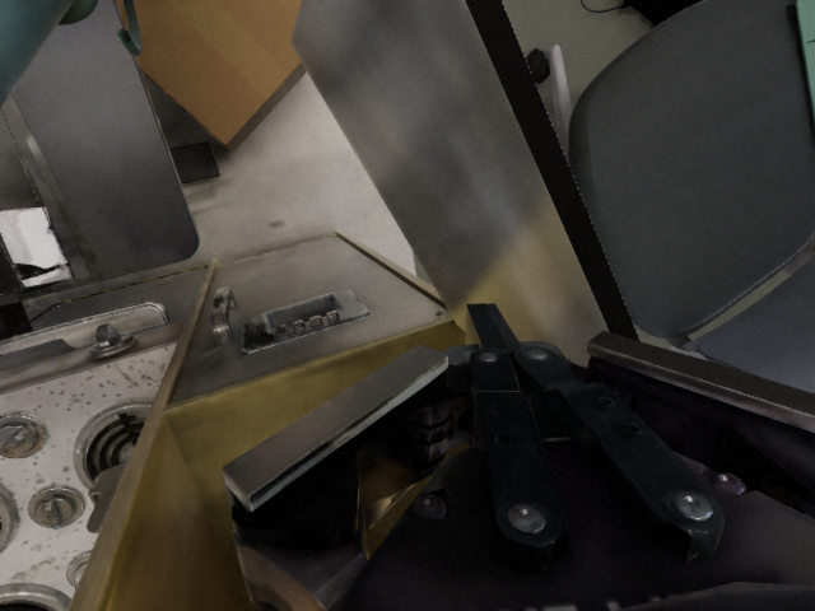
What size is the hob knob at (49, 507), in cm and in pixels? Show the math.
Actual size ≈ 3.6 cm
Opposite edges: (39, 501), (69, 518)
Size in pixels = √((69 - 39)² + (518 - 501)²) = 34 px
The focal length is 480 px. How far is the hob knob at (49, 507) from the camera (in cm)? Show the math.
Depth = focal length × actual size / size in pixels = 480 × 3.6 / 34 = 50.8 cm
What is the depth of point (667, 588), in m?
0.067
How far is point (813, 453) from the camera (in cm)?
9.2
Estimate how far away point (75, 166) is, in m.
0.346
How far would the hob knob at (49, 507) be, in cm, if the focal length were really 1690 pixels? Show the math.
Depth = focal length × actual size / size in pixels = 1690 × 3.6 / 34 = 178.9 cm
